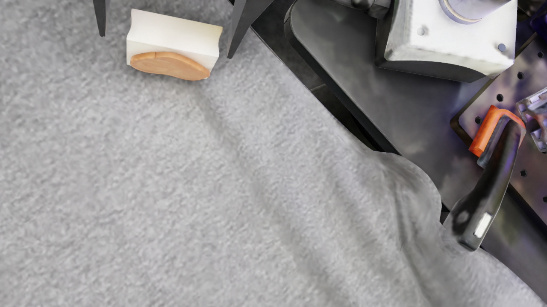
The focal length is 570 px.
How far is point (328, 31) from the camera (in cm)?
39.5
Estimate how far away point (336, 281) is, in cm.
37.1
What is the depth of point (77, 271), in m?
0.338
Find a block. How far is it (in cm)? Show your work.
Position in the image: (150, 43)
Edge pixels: (126, 37), (218, 56)
Size in pixels = √((218 - 126)² + (56 - 37)²) = 94 px
Actual size ≈ 5.1 cm
Distance from the camera = focal length · actual size / size in pixels = 570 · 5.1 / 94 = 30.9 cm
